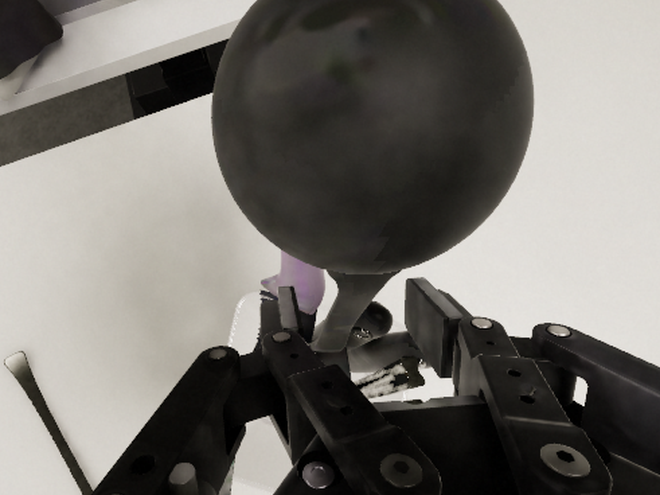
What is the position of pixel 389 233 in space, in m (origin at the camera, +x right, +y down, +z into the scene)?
(0.014, -0.003, 0.106)

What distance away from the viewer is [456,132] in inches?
3.74

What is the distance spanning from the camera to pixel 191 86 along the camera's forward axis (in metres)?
0.782

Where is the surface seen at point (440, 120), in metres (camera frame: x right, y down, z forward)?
(0.023, -0.027, 0.093)

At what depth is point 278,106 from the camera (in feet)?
0.311

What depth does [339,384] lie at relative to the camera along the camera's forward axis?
92mm

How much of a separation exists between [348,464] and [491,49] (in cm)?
9.0

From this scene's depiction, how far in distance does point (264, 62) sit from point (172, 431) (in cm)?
8.5

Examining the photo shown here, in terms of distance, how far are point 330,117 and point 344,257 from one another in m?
0.039

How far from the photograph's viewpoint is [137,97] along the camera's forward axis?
1.074 metres

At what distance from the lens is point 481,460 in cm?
8.1

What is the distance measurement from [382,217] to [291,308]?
5.4 cm

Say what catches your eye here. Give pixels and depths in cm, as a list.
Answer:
- black ladle (311, 104): 9.2 cm

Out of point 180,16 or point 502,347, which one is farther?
point 180,16

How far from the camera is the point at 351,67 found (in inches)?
3.53

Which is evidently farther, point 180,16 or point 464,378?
point 180,16

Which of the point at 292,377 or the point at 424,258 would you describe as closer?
the point at 292,377

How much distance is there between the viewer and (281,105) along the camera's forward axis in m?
0.094
